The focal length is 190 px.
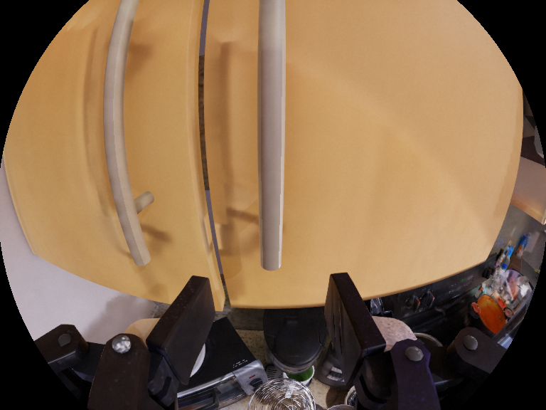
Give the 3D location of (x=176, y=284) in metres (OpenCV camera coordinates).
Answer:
(-0.082, 0.068, 0.138)

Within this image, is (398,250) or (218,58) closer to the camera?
(218,58)

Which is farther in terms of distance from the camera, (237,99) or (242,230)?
(242,230)

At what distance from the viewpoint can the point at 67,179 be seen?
0.10m

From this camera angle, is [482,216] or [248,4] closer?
[248,4]

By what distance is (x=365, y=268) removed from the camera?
0.467 feet

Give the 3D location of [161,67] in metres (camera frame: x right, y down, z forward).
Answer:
(-0.063, -0.078, 0.075)

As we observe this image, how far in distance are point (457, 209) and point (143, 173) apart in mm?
262

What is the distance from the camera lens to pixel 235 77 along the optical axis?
0.09 meters

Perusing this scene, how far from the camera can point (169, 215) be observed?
0.11 metres

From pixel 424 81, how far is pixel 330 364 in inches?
27.47

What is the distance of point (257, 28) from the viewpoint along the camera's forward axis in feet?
0.24

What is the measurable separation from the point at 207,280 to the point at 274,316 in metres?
0.42

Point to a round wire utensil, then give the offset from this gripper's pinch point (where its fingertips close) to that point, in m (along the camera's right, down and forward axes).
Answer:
[310, 393], offset (0.080, 0.364, 0.182)

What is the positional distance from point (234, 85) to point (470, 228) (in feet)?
0.88

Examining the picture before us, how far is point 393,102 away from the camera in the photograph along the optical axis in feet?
0.30

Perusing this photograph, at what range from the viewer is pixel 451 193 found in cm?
11.5

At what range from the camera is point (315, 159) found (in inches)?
4.20
